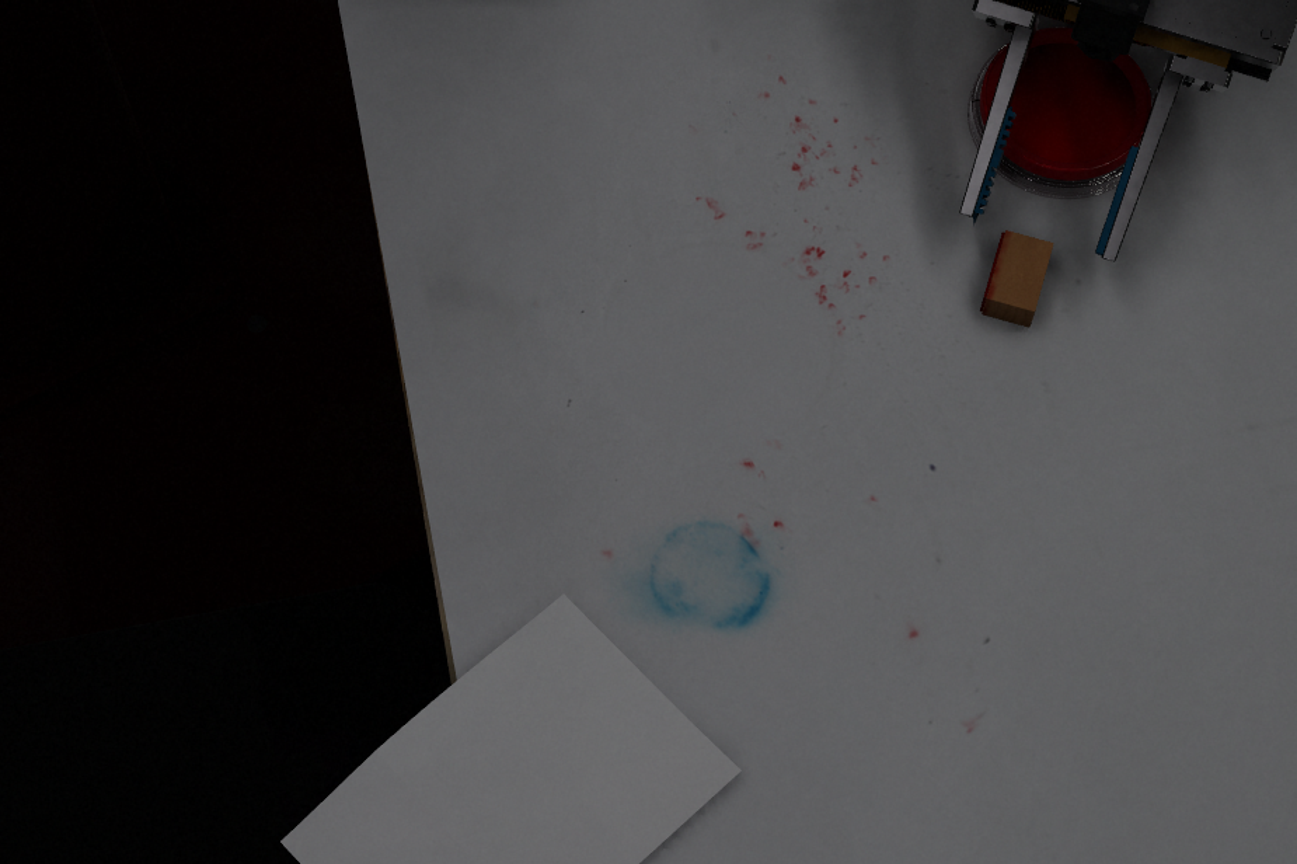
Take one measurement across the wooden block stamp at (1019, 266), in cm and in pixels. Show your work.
True span ≈ 3.8 cm
Opposite edges: (1004, 320), (1028, 235)
Span in pixels = √((1028 - 1004)² + (320 - 235)²) = 88 px
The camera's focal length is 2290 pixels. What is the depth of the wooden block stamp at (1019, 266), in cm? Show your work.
Depth = focal length × true span / span in pixels = 2290 × 3.8 / 88 = 98.9 cm
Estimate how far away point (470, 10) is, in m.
1.027
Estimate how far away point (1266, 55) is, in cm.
92.5
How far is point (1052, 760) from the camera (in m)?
0.906
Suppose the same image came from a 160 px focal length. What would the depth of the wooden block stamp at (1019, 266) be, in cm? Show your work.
Depth = focal length × true span / span in pixels = 160 × 3.8 / 88 = 6.9 cm
